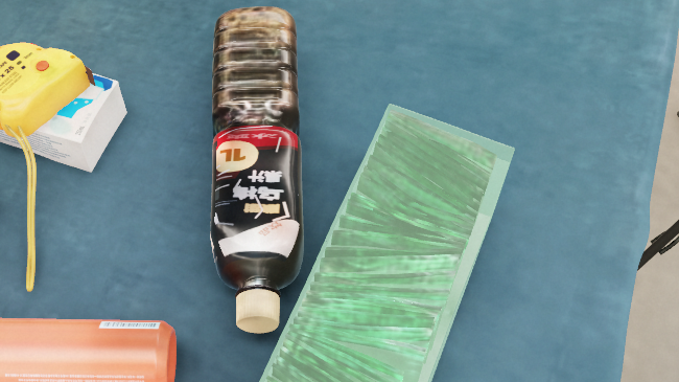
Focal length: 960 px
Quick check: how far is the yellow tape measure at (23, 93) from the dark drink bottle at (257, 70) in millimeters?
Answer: 174 millimetres
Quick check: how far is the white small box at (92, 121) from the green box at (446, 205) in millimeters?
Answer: 284 millimetres
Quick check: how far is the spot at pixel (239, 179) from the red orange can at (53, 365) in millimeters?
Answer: 178 millimetres
